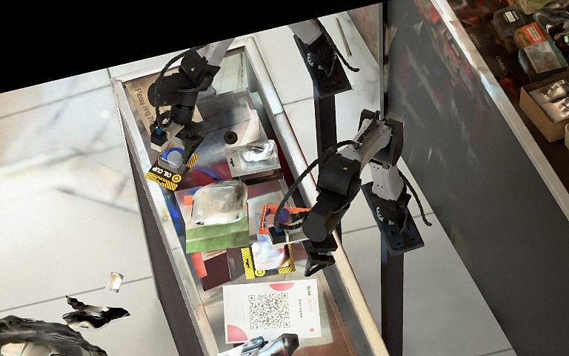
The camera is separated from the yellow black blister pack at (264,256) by 429cm.
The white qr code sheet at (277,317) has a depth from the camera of 425cm.
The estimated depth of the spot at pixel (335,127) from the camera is 487cm.
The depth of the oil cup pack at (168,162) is 447cm.
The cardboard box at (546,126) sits 455cm from the camera.
